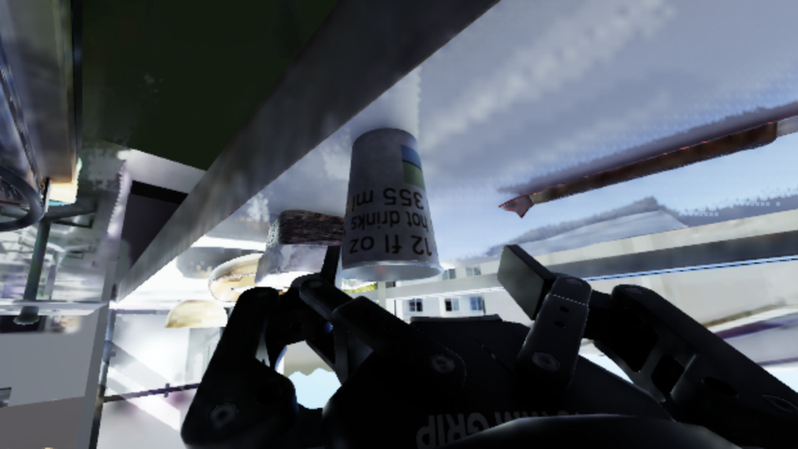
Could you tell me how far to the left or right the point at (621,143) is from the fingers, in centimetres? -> Right: 20.6 cm.
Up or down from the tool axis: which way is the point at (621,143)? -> Up.
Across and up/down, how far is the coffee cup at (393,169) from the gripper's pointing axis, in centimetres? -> Left: 0.7 cm, up: 3.3 cm.
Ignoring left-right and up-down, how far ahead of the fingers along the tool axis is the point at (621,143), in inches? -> 5.0 in.
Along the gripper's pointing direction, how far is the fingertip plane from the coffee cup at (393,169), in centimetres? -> 7.7 cm.
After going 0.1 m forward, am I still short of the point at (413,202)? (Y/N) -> N.
